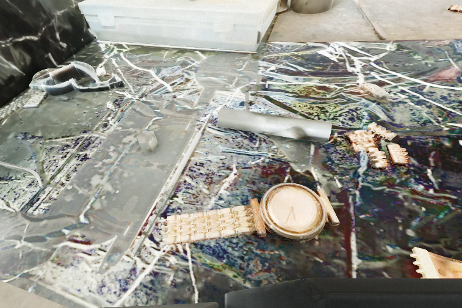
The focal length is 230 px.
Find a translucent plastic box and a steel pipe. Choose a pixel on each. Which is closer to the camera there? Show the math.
Translucent plastic box: pixel (233, 8), depth ≈ 27.6 cm
Steel pipe: pixel (311, 134), depth ≈ 18.7 cm
Compare the depths: 18.7 < 27.6
Answer: steel pipe
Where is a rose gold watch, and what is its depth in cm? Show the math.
Location: (287, 208)
Edges: (180, 214), (334, 213)
Size in the image = √((334 - 180)² + (214 - 213)²) = 154 px
Real size ≈ 10.2 cm
Distance = focal length · real size / size in the image = 230 · 10.2 / 154 = 15.2 cm
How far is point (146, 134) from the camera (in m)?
0.20
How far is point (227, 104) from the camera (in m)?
0.24
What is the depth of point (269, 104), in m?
0.24
